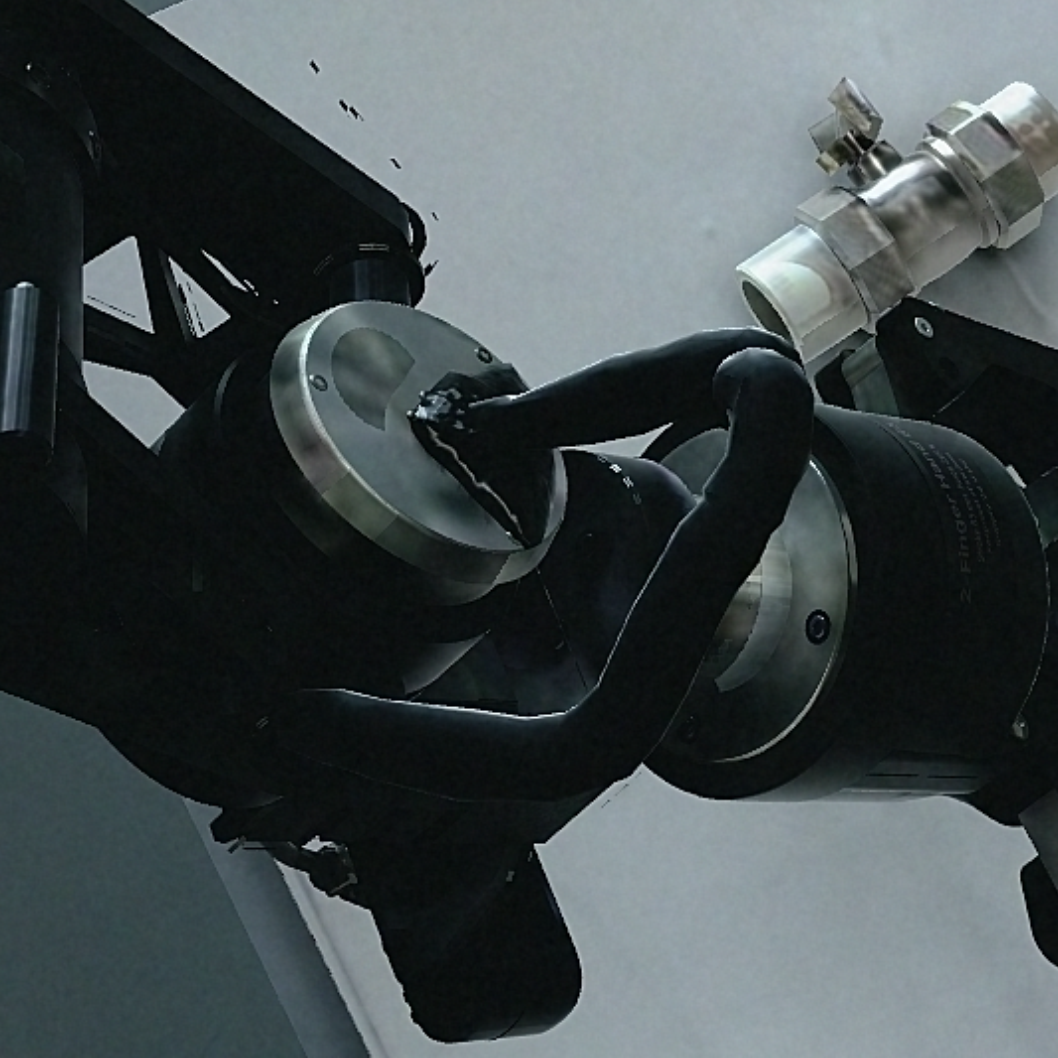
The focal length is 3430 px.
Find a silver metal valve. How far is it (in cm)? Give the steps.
Pixel: (910, 235)
Edge pixels: (736, 283), (1037, 91)
Size in pixels = sqrt((1037 - 736)^2 + (283 - 91)^2) = 357 px
Real size ≈ 9.9 cm
Depth = focal length * real size / size in pixels = 3430 * 9.9 / 357 = 95.1 cm
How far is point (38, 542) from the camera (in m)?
0.462
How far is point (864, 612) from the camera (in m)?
0.606
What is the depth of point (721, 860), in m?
0.885
